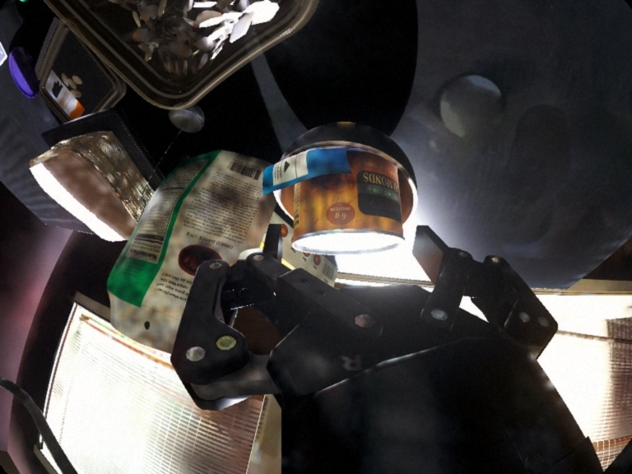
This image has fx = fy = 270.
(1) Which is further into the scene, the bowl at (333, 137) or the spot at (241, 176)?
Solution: The spot at (241, 176).
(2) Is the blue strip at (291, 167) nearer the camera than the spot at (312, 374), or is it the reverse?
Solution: The spot at (312, 374).
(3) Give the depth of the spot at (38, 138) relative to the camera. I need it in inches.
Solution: 11.2 in.
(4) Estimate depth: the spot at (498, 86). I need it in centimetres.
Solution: 14.7 cm.
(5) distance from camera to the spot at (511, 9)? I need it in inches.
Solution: 3.7 in.
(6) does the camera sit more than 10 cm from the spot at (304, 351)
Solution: No.
